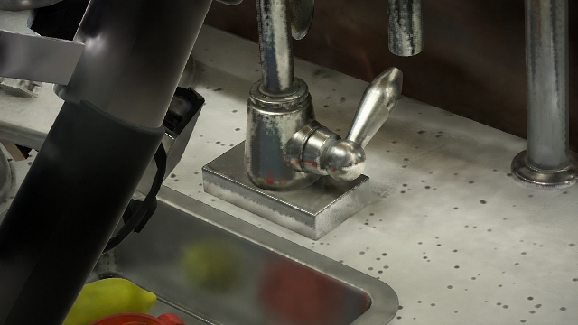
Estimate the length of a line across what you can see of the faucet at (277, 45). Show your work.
Actual span ≈ 1.9 cm
Endpoints: (259, 47), (292, 45)
Span in the image = √((292 - 259)² + (47 - 45)²) = 33 px
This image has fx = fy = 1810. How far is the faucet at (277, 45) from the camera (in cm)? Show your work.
Depth = focal length × actual span / span in the image = 1810 × 1.9 / 33 = 104.2 cm
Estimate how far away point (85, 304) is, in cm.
106.1
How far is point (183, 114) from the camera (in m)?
0.875
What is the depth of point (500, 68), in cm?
111.4
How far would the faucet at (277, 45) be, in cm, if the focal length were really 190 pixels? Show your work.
Depth = focal length × actual span / span in the image = 190 × 1.9 / 33 = 10.9 cm
